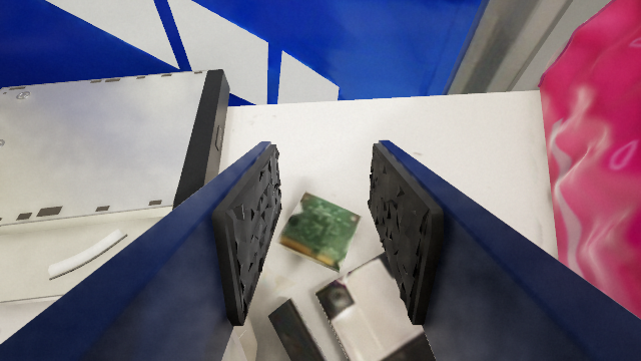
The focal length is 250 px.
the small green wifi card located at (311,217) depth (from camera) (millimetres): 108
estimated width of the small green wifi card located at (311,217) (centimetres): 2.8
